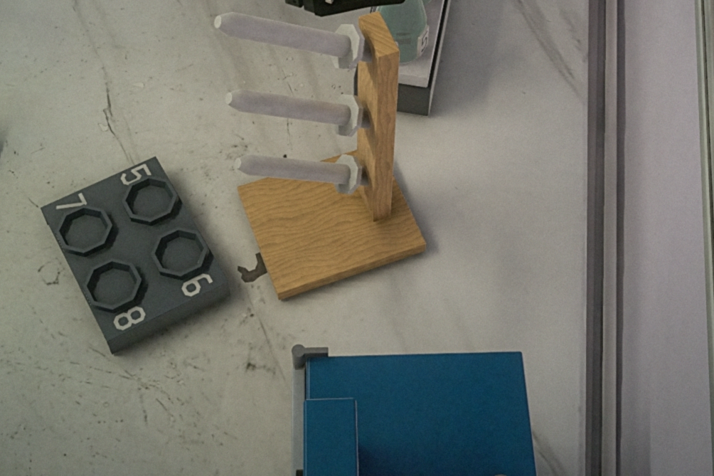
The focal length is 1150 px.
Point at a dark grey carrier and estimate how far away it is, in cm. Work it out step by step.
Location: (134, 218)
Opposite edges: (76, 280), (194, 222)
Size in the image = sqrt((194 - 76)^2 + (280 - 222)^2) = 131 px
Real size ≈ 10.4 cm
Depth = focal length * real size / size in the image = 1150 * 10.4 / 131 = 91.3 cm
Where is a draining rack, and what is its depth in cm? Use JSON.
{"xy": [296, 213], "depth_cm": 96.5}
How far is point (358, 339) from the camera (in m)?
0.92
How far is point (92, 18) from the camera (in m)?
1.10
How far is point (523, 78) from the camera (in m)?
1.07
